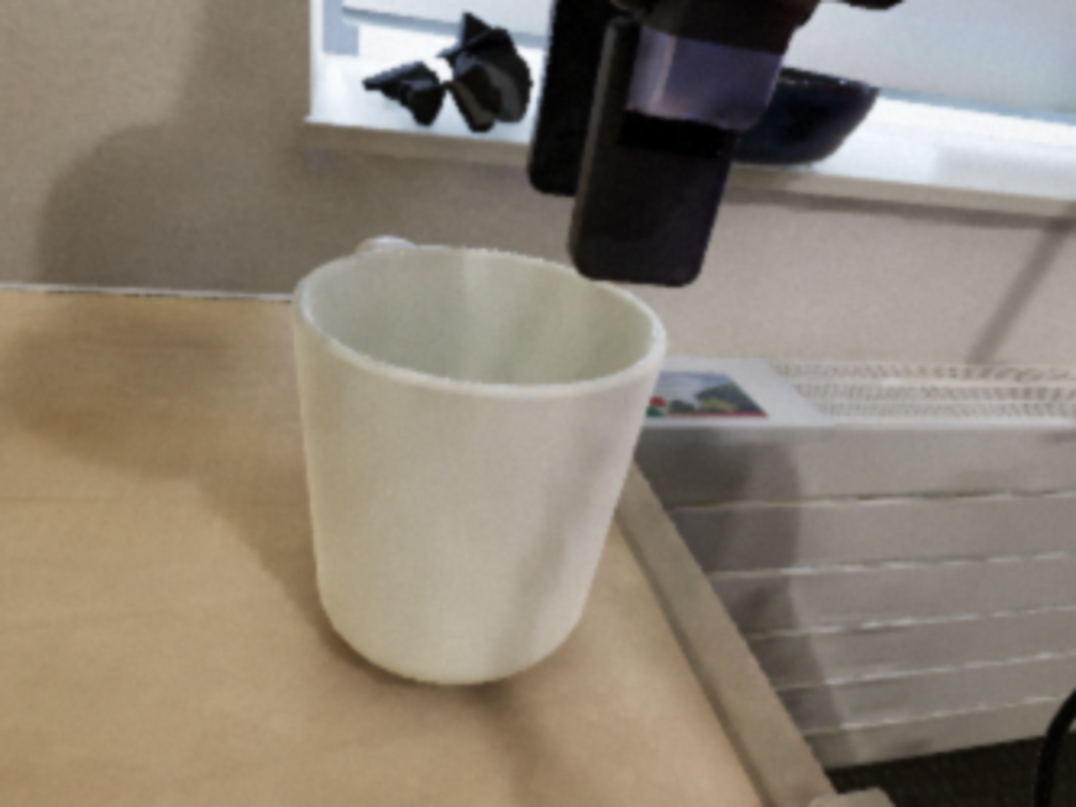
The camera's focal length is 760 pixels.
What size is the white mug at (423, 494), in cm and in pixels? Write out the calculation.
Real size ≈ 12.1 cm
Edge pixels: (370, 661), (502, 252)
Apparent size = √((502 - 370)² + (661 - 252)²) = 430 px
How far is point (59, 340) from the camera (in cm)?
34.7
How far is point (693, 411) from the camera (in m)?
0.56
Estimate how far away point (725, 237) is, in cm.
61.8
